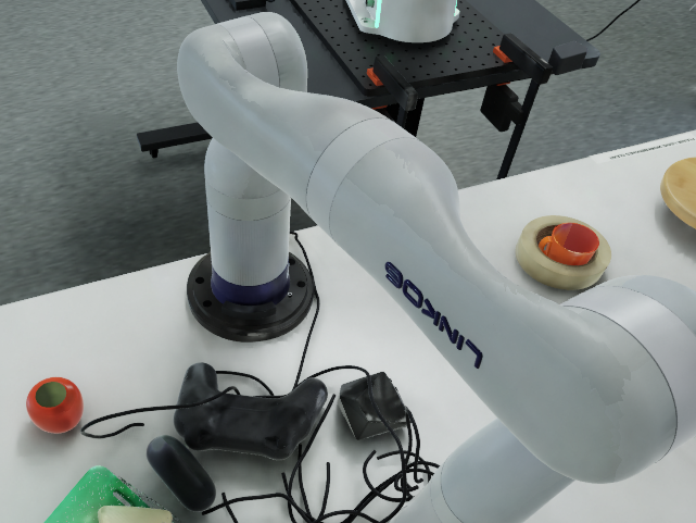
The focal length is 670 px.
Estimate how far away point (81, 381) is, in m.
0.77
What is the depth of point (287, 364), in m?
0.78
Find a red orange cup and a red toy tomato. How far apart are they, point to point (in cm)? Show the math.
Red orange cup: pixel (579, 240), depth ~ 89.0 cm
Red toy tomato: pixel (62, 405), depth ~ 69.3 cm
Difference across the image ~ 64.9 cm
Depth difference = 89.0 - 69.3 = 19.7 cm
Total distance = sqrt(difference across the image**2 + depth difference**2) = sqrt(64.9**2 + 19.7**2) = 67.8 cm
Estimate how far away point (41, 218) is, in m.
2.09
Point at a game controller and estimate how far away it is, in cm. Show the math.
Pixel: (279, 430)
Edge pixels: (183, 440), (319, 414)
Size in the image = sqrt((319 - 183)**2 + (440 - 414)**2) = 138 px
Physical size ~ 14.1 cm
Distance = focal length * physical size / size in the image = 670 * 14.1 / 138 = 68.5 cm
